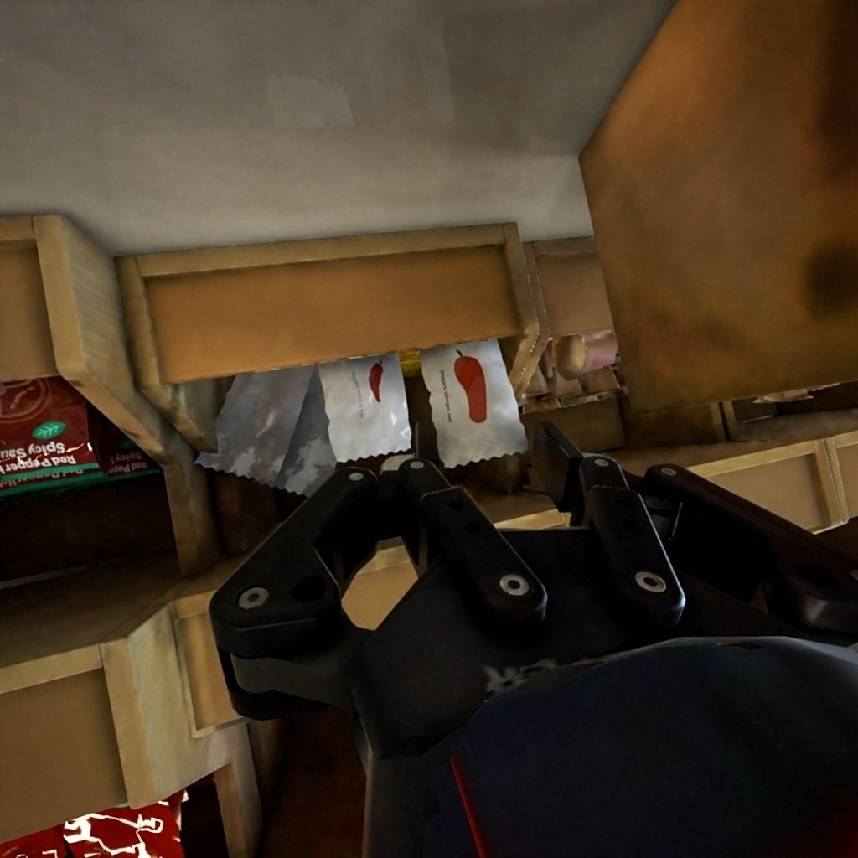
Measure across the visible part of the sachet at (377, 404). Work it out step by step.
True size: about 3.8 cm
Edge pixels: (326, 413), (406, 400)
Apparent size = sqrt((406 - 326)^2 + (413 - 400)^2) = 81 px
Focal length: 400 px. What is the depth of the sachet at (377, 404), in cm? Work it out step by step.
Distance = focal length * true size / apparent size = 400 * 3.8 / 81 = 18.8 cm
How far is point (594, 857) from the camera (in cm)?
2.9
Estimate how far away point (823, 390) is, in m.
0.371
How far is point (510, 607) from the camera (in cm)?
6.9
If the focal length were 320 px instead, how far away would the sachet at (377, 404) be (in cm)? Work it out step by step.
Distance = focal length * true size / apparent size = 320 * 3.8 / 81 = 15.0 cm
